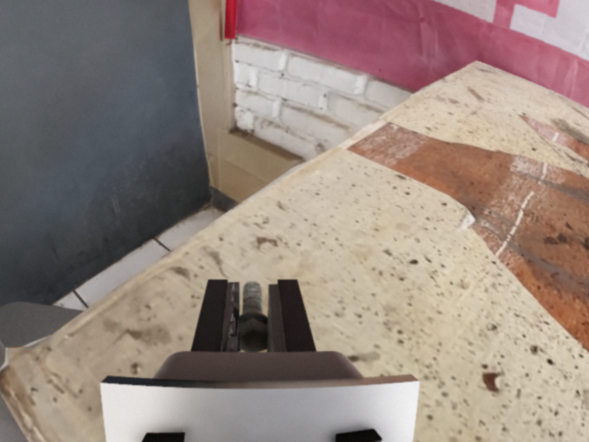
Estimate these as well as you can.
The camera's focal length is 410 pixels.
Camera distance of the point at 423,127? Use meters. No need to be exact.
~0.36 meters

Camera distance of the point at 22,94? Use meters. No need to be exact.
~0.70 meters

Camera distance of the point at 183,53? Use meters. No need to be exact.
~1.04 meters

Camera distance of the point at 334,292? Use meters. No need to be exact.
~0.19 meters

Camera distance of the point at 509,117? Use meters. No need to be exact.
~0.42 meters

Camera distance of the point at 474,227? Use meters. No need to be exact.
~0.24 meters

